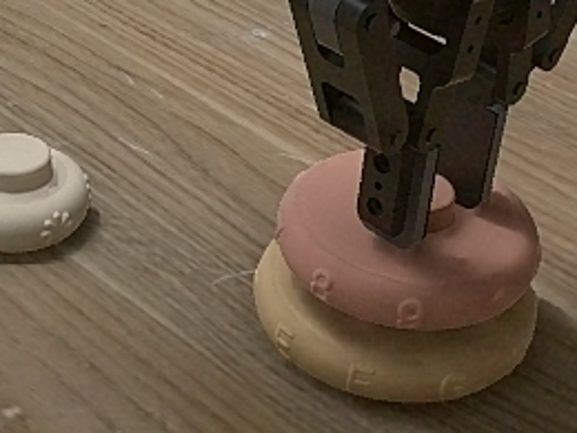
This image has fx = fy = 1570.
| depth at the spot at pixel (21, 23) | 67.2 cm |
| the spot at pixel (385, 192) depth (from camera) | 47.2 cm |
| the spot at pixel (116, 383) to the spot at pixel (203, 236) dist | 8.3 cm |
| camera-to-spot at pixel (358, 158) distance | 52.9 cm |
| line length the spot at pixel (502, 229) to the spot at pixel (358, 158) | 5.8 cm |
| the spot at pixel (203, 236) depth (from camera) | 55.8 cm |
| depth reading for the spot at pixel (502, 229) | 50.2 cm |
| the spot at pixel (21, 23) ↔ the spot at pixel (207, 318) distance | 20.8 cm |
